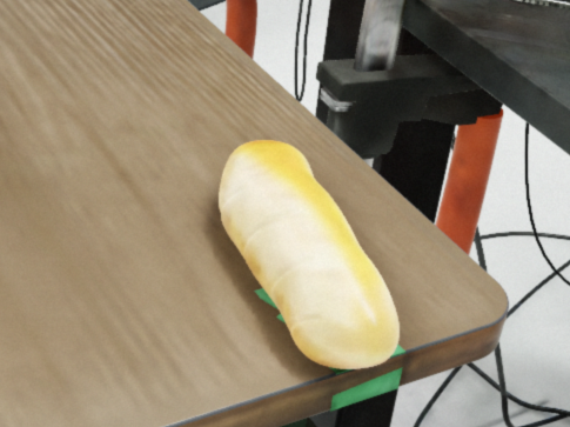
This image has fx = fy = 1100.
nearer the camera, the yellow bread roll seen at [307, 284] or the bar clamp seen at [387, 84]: the yellow bread roll
